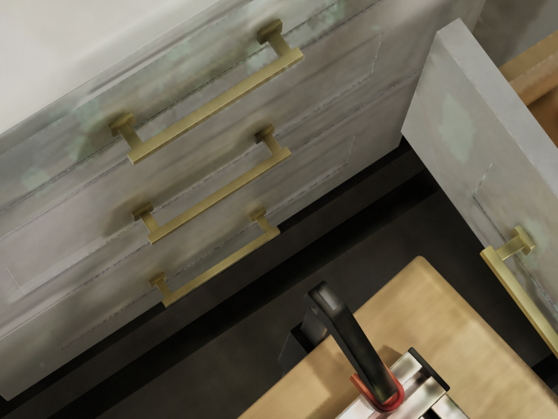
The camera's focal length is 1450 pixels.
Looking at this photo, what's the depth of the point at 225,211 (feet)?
4.7
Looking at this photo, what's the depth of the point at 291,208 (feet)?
5.3
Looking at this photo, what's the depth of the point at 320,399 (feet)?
3.3
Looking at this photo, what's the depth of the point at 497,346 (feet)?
3.3
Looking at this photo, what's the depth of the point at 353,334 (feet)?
3.1
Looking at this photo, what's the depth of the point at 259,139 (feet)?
4.1
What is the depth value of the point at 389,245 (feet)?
5.8
